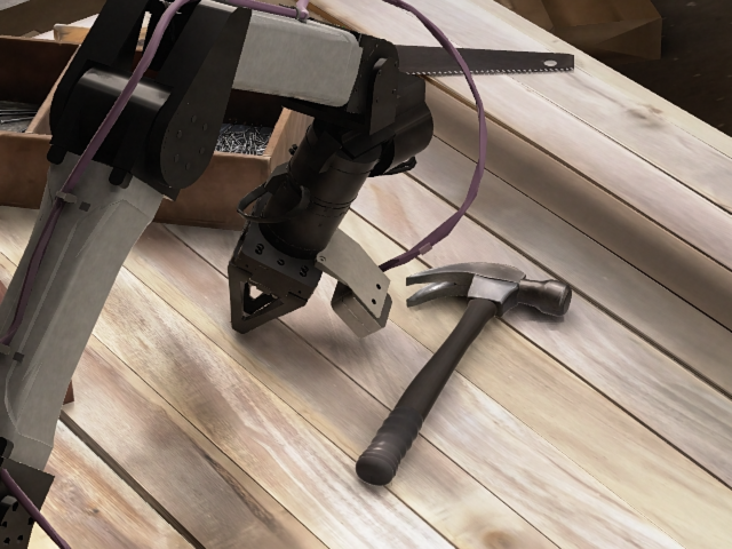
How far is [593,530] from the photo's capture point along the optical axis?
1589 mm

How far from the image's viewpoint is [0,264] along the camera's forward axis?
187.5 cm

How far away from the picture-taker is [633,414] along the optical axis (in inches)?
66.71

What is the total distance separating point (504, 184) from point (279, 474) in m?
0.428

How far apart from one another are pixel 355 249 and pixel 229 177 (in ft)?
0.580

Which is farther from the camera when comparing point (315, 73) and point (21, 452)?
point (315, 73)

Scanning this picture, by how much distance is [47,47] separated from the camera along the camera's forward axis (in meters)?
2.041

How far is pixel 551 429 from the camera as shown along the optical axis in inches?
66.21

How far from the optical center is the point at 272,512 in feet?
5.285

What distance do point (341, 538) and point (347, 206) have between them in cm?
26.3

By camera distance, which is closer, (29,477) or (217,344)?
(29,477)

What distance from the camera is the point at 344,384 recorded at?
1.731 meters

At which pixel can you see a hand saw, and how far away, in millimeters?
(477, 62), 2122 millimeters

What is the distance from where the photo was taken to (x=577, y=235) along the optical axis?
189.3 centimetres

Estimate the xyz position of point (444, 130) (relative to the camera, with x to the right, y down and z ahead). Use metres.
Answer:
(0.071, -0.130, 2.035)

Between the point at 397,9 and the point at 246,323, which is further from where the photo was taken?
the point at 397,9

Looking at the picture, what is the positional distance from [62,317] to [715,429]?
534 millimetres

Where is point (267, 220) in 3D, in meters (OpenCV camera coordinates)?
(-0.074, -0.041, 1.675)
